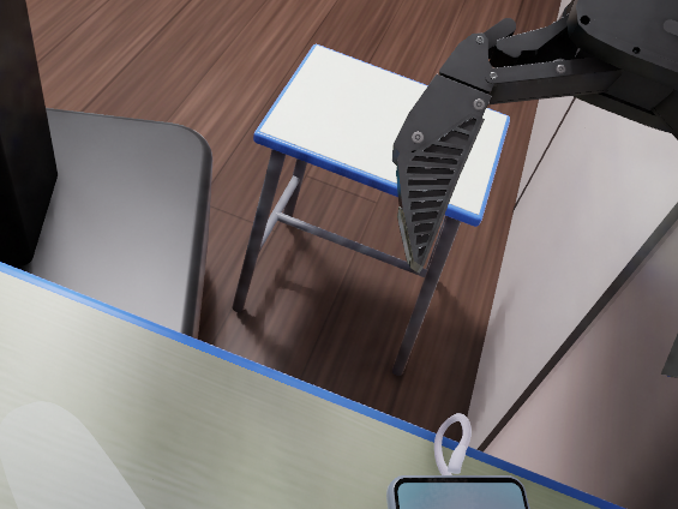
> Could you estimate how far the stool @ column 367, row 109 is from the camera? Tell me briefly.
1.043m from the camera.
> Which one is less deep in the scene, the surface at column 43, row 84 or the surface at column 281, row 293? Use a full sentence.
It looks like the surface at column 281, row 293 is nearer.
> Tell me which of the surface at column 107, row 301 and the surface at column 610, row 357 sits nearer to the lens. Tell me briefly.
The surface at column 610, row 357 is closer.
> Camera-to-surface at column 529, row 313 range? Tell me briefly.
Roughly 1.055m.
> In this picture, how far from the camera is the surface at column 225, row 246? Tell me briefly.
Around 1.381m.
> The stool @ column 367, row 109 and the surface at column 610, row 357: distance? Tell me briefly.
Somewhere around 0.543m.
> Please verify whether the lens is less than 3m from the surface at column 348, row 293. (Y/N)
Y
